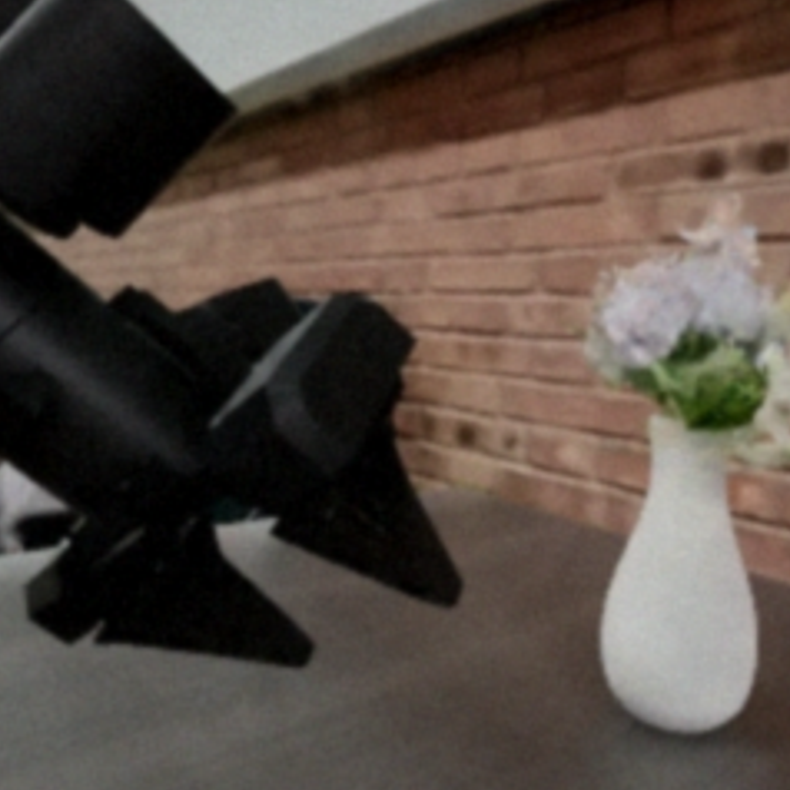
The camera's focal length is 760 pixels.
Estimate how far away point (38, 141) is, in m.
0.202
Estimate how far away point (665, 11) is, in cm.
90.9
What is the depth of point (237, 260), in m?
1.774
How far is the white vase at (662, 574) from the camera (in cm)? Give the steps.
True size ≈ 8.6 cm
Opposite edges: (614, 574), (746, 574)
Size in the image = 746 - 614 = 132 px
Depth = focal length × true size / size in the image = 760 × 8.6 / 132 = 49.5 cm
